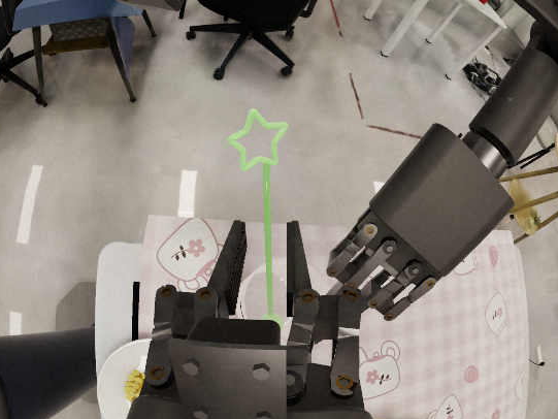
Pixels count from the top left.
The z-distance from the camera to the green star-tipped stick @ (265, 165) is 0.196 metres.
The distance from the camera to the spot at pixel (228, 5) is 1.025 metres.
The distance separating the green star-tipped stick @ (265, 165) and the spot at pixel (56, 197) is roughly 1.265 metres.
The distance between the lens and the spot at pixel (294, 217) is 1.247 metres.
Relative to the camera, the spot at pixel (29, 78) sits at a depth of 1.118 metres.
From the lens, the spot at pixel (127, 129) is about 1.185 metres away.
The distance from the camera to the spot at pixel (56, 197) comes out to 0.999 metres.
